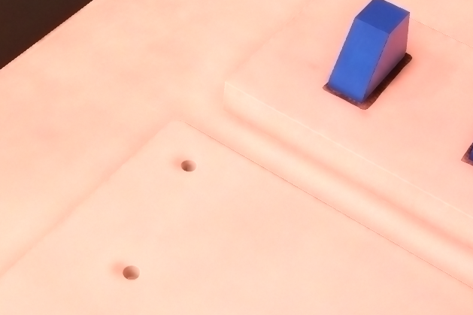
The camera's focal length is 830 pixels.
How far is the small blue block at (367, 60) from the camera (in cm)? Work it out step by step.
True size ≈ 2.3 cm
Edges: (350, 98), (394, 4)
Size in the image = √((394 - 350)² + (98 - 4)²) = 104 px
Distance = focal length · true size / size in the image = 830 · 2.3 / 104 = 18.4 cm
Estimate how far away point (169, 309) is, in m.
0.158
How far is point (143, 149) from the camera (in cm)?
18.2
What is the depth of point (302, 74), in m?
0.198
